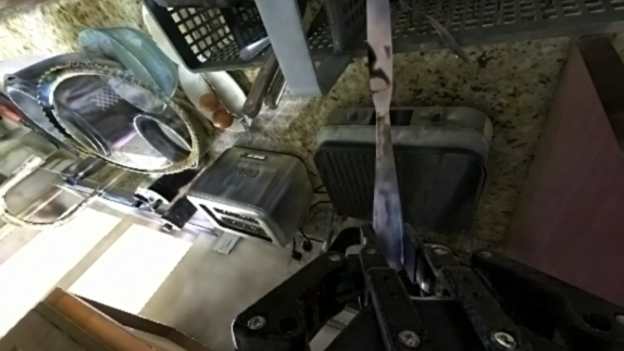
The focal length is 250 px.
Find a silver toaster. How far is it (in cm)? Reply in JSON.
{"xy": [244, 179], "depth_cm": 59.7}
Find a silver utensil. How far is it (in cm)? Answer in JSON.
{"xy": [384, 229], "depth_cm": 15.2}
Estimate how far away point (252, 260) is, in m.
0.764
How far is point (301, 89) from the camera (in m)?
0.210
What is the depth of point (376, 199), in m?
0.158
